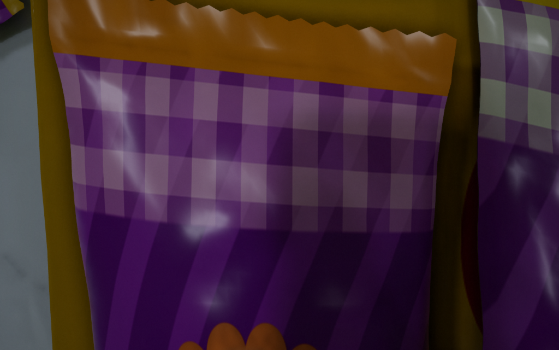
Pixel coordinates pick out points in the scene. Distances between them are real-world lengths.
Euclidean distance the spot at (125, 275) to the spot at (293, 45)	6 cm.
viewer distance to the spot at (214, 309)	9 cm.
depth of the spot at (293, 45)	10 cm.
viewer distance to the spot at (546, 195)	9 cm.
